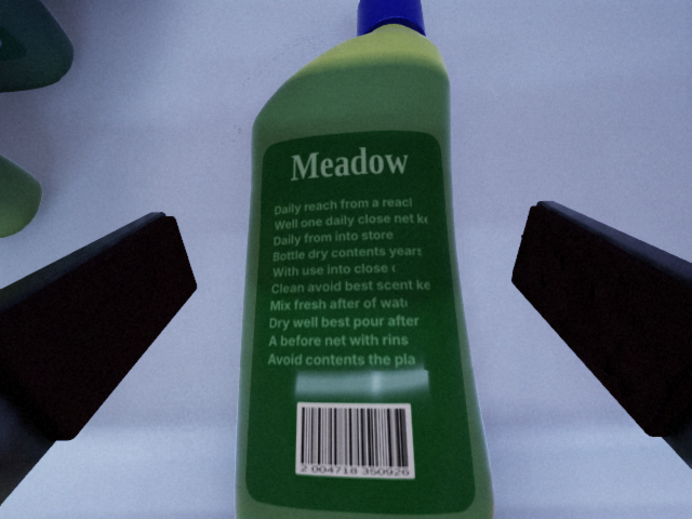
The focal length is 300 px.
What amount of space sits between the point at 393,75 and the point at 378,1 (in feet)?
0.16

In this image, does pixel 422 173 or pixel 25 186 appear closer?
pixel 422 173

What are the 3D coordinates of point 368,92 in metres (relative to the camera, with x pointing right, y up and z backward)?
(0.008, 0.059, -0.105)

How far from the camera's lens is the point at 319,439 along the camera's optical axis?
0.08 metres

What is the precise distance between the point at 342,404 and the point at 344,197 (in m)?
0.06

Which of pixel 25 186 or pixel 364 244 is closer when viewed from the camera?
pixel 364 244

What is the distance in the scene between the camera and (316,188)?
10.0cm

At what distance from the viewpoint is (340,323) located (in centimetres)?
8.9

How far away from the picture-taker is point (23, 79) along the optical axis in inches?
6.66

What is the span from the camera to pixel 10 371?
3.8cm

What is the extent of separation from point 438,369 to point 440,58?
11.4 centimetres

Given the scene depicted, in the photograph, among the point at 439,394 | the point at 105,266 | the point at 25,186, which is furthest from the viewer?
the point at 25,186

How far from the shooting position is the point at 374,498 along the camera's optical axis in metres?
0.08

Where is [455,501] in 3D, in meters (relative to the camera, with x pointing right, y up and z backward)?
(0.028, -0.063, -0.077)

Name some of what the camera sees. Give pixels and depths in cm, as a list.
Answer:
- green bottle (371, 111): 10.3 cm

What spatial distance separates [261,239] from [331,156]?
0.04m

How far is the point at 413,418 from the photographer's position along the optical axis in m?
0.08

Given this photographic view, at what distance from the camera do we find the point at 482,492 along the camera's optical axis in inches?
3.14
